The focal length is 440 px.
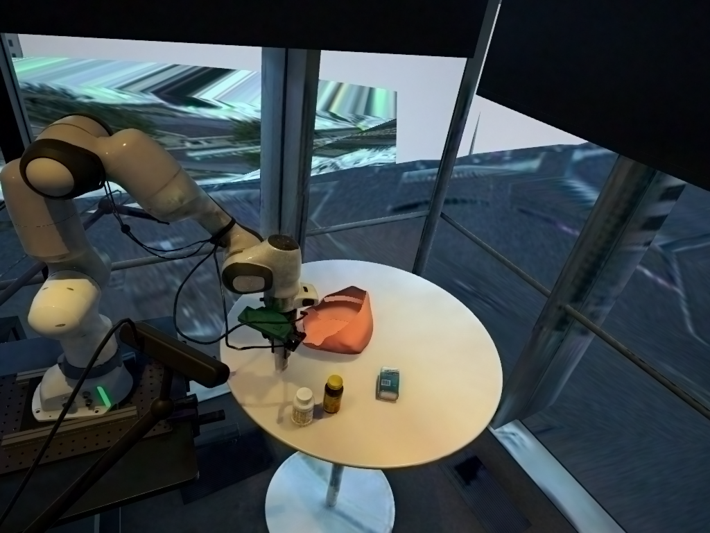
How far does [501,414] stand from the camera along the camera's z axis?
2.385 metres

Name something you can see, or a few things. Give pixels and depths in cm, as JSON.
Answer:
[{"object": "white pill bottle", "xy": [302, 415], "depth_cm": 109.7}, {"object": "orange hollow shell", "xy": [332, 332], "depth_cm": 142.5}, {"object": "brown bottle", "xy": [331, 400], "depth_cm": 113.1}]

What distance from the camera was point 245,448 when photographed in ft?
7.149

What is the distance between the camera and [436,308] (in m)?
1.606

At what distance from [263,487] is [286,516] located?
0.576ft

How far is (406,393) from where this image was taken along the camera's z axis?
49.59 inches

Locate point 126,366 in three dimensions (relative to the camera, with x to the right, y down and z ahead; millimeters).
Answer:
(-656, 286, 1256)

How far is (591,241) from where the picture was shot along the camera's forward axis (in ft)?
5.758

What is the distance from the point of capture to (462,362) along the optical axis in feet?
4.570

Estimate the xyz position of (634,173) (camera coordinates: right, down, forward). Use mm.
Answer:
(1033, -344, 1616)

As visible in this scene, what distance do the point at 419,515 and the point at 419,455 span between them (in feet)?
3.787

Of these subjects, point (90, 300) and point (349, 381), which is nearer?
point (90, 300)

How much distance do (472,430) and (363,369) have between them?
346 mm

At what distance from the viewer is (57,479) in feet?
3.258

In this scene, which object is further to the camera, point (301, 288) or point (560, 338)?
point (560, 338)

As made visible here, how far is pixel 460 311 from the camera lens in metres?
1.612

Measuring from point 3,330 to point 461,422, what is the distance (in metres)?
1.405

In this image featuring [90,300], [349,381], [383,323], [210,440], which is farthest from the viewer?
[210,440]
